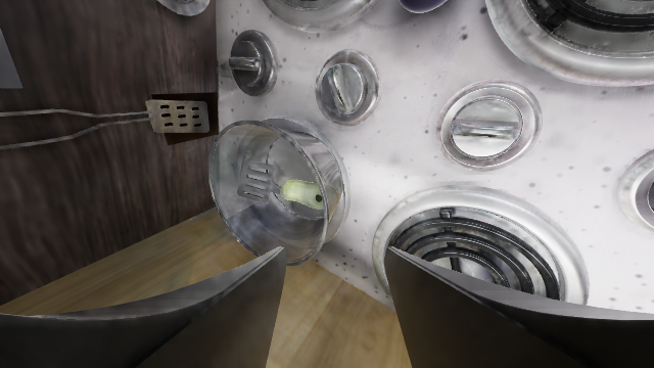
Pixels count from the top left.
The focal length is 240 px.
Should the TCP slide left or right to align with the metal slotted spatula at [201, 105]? Left
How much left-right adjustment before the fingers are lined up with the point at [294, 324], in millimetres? Left: 31 mm
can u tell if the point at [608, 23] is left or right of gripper Right
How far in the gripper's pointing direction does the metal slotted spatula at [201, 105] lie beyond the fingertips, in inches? 6.0 in
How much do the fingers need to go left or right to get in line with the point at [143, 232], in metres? Left: 0.188 m
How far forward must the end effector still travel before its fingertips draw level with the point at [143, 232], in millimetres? 90 mm
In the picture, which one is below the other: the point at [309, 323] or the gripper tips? The point at [309, 323]
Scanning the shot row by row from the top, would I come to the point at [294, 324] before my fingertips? No
